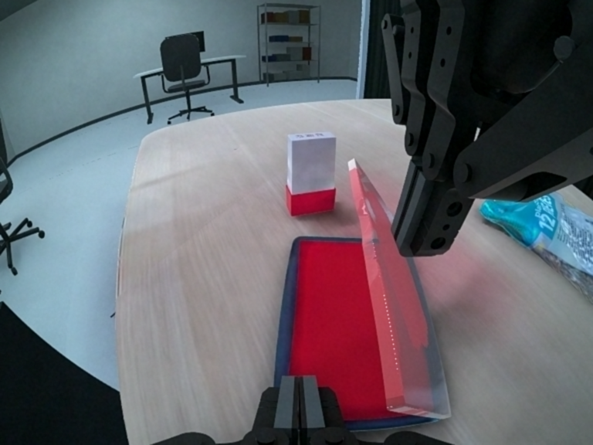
### Please report the left/right offset of the white stamp near [310, 179] from the gripper.
Best guess: 10 mm to the right.

### How far must you still advance to be level with the white stamp near [310, 179]?
Estimated 100 mm.

